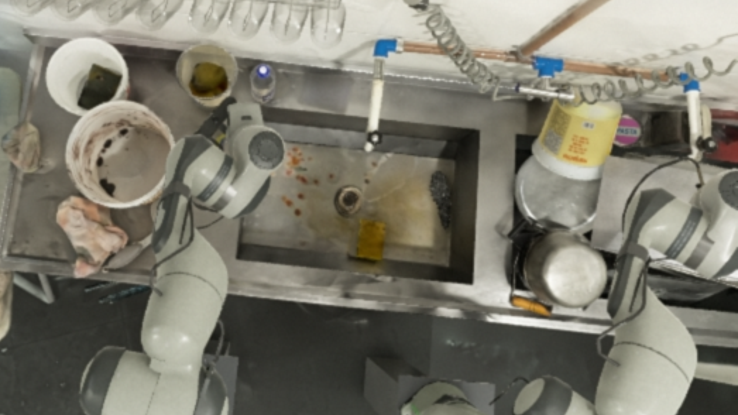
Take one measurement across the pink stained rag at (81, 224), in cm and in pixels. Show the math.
Real size ≈ 17.2 cm
Edge pixels: (66, 199), (104, 259)
Size in the image = √((104 − 66)² + (259 − 199)²) = 71 px
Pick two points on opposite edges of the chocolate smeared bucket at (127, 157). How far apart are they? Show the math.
Real size ≈ 23.7 cm
Edge pixels: (104, 205), (131, 101)
Size in the image = √((131 − 104)² + (205 − 101)²) = 107 px
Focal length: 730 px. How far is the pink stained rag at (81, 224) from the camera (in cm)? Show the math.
Distance = focal length × real size / size in the image = 730 × 17.2 / 71 = 176.8 cm
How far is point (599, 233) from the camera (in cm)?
165.6
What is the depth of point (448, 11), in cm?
141.5
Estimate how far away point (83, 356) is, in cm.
255.3
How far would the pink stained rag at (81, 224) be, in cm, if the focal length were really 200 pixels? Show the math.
Distance = focal length × real size / size in the image = 200 × 17.2 / 71 = 48.5 cm
